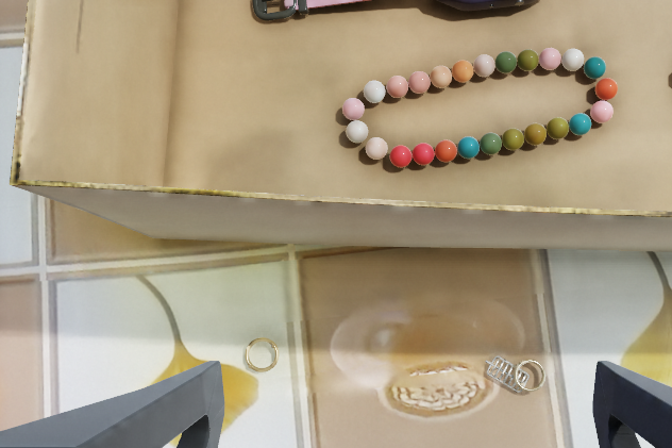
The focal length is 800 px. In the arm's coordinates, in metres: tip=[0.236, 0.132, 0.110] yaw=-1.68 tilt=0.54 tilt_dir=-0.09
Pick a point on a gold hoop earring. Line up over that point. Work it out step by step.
Gold hoop earring: pixel (276, 352)
Where the gripper would land: (413, 374)
Error right in the image ≈ -0.055 m
Error up in the image ≈ 0.008 m
Image right, in the arm's axes = (cos(yaw), sin(yaw)) = (cos(-1.68), sin(-1.68)) = (-0.109, -0.994)
Image up, in the arm's axes = (-sin(yaw), cos(yaw)) = (0.994, -0.109)
Move = error right * image right + error up * image up = -0.055 * (-0.109, -0.994) + 0.008 * (0.994, -0.109) = (0.014, 0.054) m
Target = tip + move = (0.236, 0.132) + (0.014, 0.054) = (0.250, 0.186) m
Length of the move = sqrt(0.014^2 + 0.054^2) = 0.056 m
Lined up already (within 0.02 m)? 0.056 >= 0.02, so no
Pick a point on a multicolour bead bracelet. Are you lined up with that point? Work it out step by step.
Multicolour bead bracelet: pixel (423, 83)
Where the gripper would land: (413, 374)
Error right in the image ≈ 0.005 m
Error up in the image ≈ 0.120 m
Image right, in the arm's axes = (cos(yaw), sin(yaw)) = (cos(-1.68), sin(-1.68)) = (-0.109, -0.994)
Image up, in the arm's axes = (-sin(yaw), cos(yaw)) = (0.994, -0.109)
Move = error right * image right + error up * image up = 0.005 * (-0.109, -0.994) + 0.120 * (0.994, -0.109) = (0.119, -0.018) m
Target = tip + move = (0.236, 0.132) + (0.119, -0.018) = (0.355, 0.114) m
Length of the move = sqrt(0.119^2 + (-0.018)^2) = 0.120 m
Lined up (within 0.02 m)? 0.120 >= 0.02, so no
